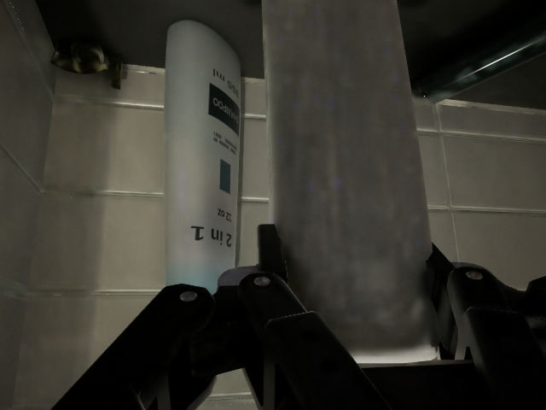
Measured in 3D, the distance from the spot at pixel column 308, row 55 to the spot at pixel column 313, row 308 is 82 millimeters.
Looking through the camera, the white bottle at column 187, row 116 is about 306 millimeters away.
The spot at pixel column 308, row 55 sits 153 millimeters from the camera.
